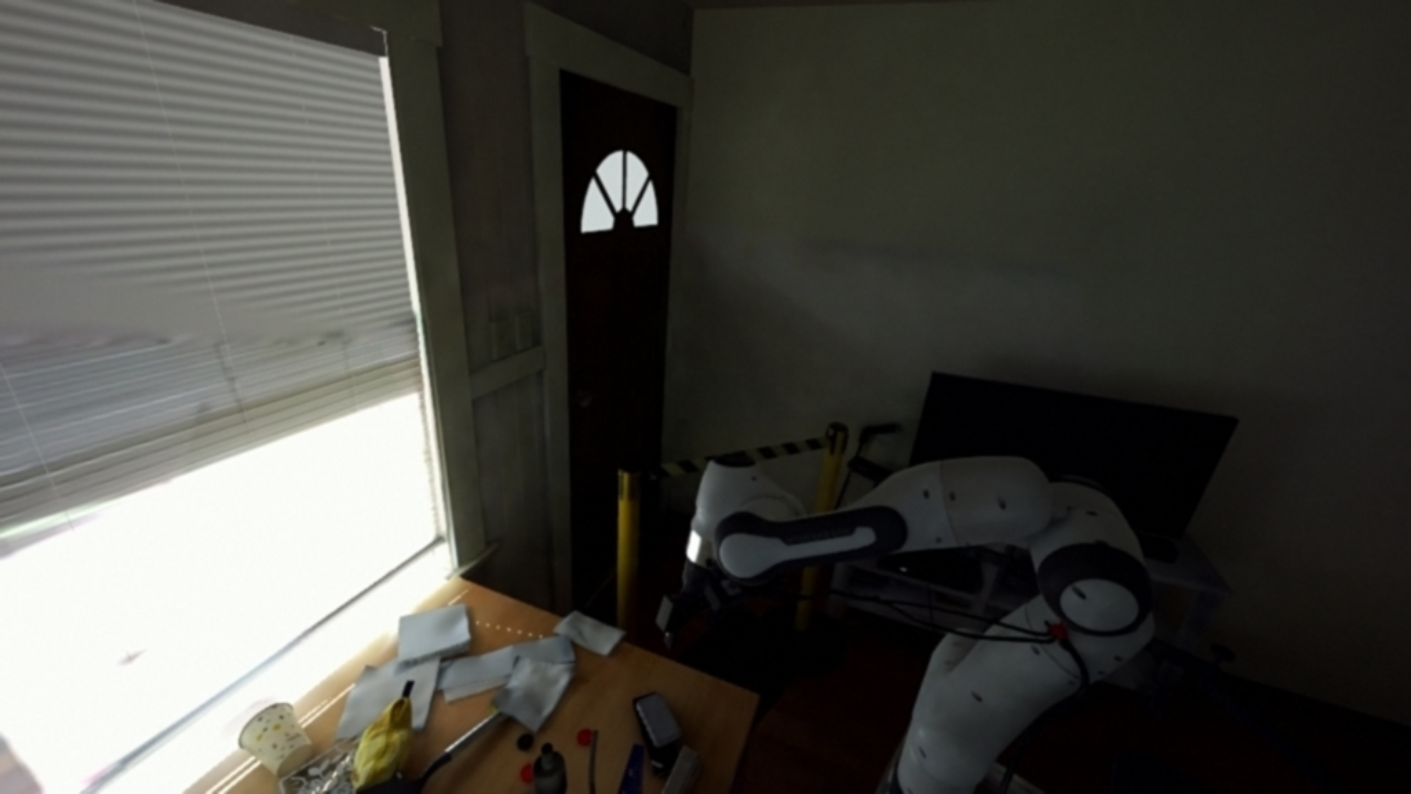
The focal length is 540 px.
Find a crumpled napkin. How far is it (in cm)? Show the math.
Pixel: (547, 688)
Opposite edges: (513, 717), (549, 663)
Apparent span = sqrt((549 - 513)**2 + (717 - 663)**2) = 65 px
Physical span ~ 14.5 cm
Depth = focal length * physical span / apparent span = 540 * 14.5 / 65 = 120.5 cm
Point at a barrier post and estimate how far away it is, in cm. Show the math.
Pixel: (799, 636)
Opposite edges: (774, 606), (825, 669)
Apparent span = sqrt((825 - 774)**2 + (669 - 606)**2) = 81 px
Physical span ~ 34.5 cm
Depth = focal length * physical span / apparent span = 540 * 34.5 / 81 = 230.0 cm
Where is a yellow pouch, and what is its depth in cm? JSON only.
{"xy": [394, 731], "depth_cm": 102.9}
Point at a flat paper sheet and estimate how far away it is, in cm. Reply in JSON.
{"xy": [455, 674], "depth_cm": 121.4}
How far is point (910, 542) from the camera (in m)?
0.671
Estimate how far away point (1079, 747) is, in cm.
195.2
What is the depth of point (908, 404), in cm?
244.4
